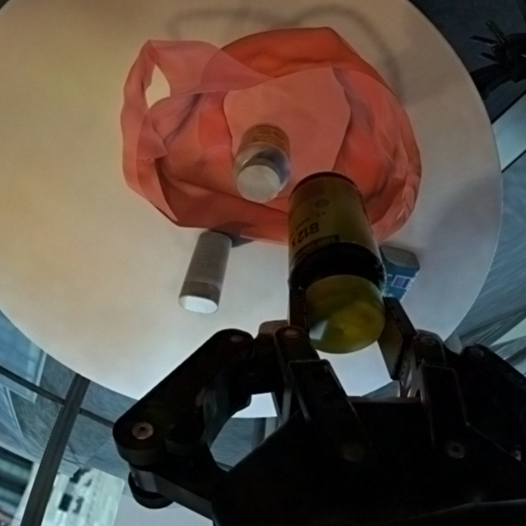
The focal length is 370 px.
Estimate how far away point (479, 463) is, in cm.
7.5
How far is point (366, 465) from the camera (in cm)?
6.9
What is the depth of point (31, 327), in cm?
65.9
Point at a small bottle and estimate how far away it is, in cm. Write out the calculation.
Pixel: (202, 268)
Endpoints: (192, 256), (227, 264)
Size in pixels = sqrt((227 - 192)^2 + (264 - 256)^2) = 36 px
True size ≈ 4.4 cm
Depth = focal length * true size / size in pixels = 370 * 4.4 / 36 = 45.2 cm
